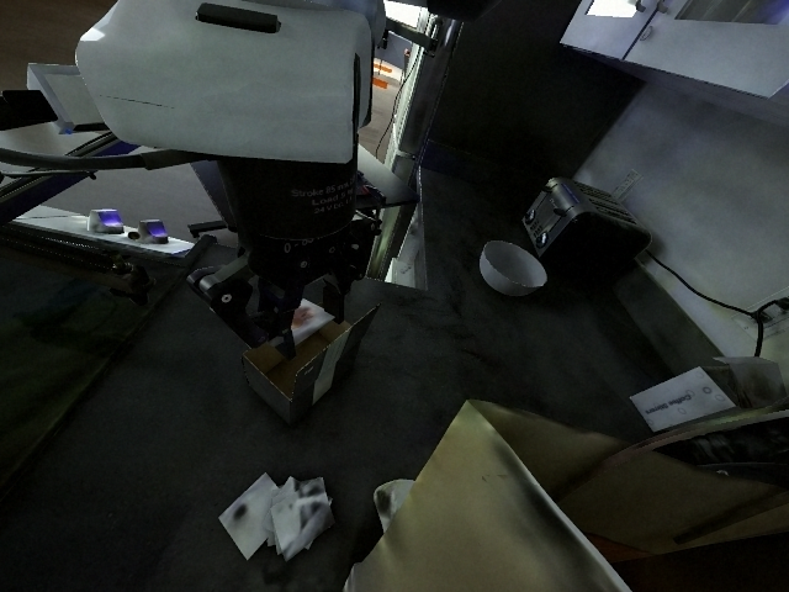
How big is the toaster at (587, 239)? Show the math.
Real size ≈ 34.0 cm
Edge pixels: (540, 192), (618, 271)
Apparent size = sqrt((618 - 540)^2 + (271 - 192)^2) = 111 px
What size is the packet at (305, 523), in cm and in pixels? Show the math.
Real size ≈ 5.0 cm
Edge pixels: (288, 497), (315, 538)
Apparent size = sqrt((315 - 288)^2 + (538 - 497)^2) = 49 px
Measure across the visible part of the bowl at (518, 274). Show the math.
Real size ≈ 16.6 cm
Edge pixels: (481, 255), (542, 286)
Apparent size = sqrt((542 - 481)^2 + (286 - 255)^2) = 68 px
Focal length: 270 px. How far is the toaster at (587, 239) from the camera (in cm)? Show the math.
Distance from the camera = focal length * real size / apparent size = 270 * 34.0 / 111 = 82.7 cm
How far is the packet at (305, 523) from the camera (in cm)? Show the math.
Distance from the camera = focal length * real size / apparent size = 270 * 5.0 / 49 = 27.6 cm
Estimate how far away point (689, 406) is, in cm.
48.5
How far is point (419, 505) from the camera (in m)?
0.152
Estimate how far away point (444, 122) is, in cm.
102.3
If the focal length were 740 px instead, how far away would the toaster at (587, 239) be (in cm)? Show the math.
Distance from the camera = focal length * real size / apparent size = 740 * 34.0 / 111 = 226.7 cm
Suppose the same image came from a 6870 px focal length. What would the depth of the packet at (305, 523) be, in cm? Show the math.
Distance from the camera = focal length * real size / apparent size = 6870 * 5.0 / 49 = 701.0 cm
